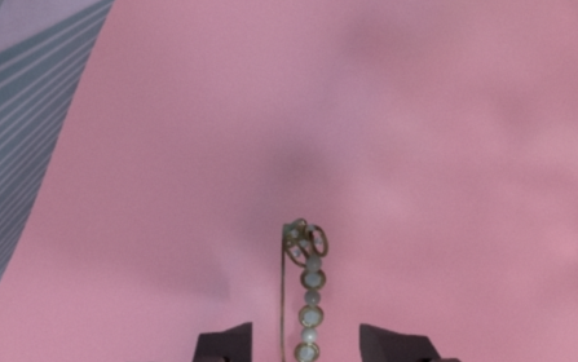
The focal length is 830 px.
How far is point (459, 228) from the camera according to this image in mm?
251

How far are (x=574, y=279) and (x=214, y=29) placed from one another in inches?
5.20

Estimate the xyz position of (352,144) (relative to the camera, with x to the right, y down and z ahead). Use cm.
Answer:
(1.8, -1.1, 24.3)

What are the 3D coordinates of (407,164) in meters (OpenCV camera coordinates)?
(0.035, -0.005, 0.245)

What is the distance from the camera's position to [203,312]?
25.8cm

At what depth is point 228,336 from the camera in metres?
0.197

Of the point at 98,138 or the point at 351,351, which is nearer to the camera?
the point at 98,138

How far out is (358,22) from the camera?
231 millimetres

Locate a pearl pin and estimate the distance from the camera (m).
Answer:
(304, 232), 0.243 m

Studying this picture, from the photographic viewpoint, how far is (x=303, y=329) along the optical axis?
254 millimetres

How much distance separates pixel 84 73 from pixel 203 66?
1.35 inches

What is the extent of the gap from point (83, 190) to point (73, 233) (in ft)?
0.046

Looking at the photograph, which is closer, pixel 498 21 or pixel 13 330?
pixel 498 21

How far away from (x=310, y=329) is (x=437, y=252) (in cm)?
4.4

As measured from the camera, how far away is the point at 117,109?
9.36 inches

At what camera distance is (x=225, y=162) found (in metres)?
0.243

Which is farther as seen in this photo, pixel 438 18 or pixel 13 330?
pixel 13 330

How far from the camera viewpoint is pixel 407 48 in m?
0.234
